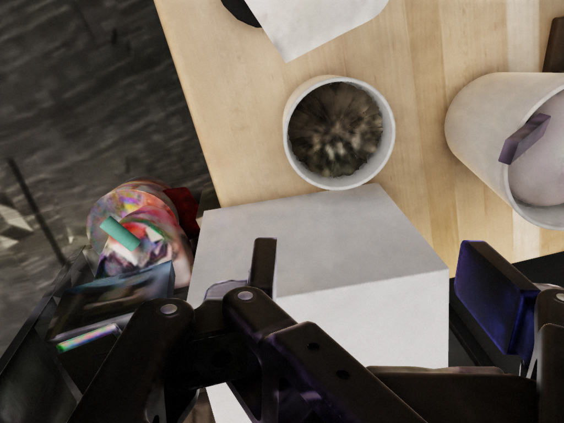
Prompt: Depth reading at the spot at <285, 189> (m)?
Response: Its depth is about 0.40 m.

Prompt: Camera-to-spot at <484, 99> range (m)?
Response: Somewhere near 0.32 m.

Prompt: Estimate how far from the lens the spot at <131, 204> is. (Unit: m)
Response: Close to 1.27 m.

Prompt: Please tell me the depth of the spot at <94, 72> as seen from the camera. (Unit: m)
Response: Around 1.29 m.

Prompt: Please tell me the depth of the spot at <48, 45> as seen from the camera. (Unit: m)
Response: 1.26 m or so.

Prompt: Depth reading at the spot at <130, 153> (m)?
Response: Close to 1.40 m.

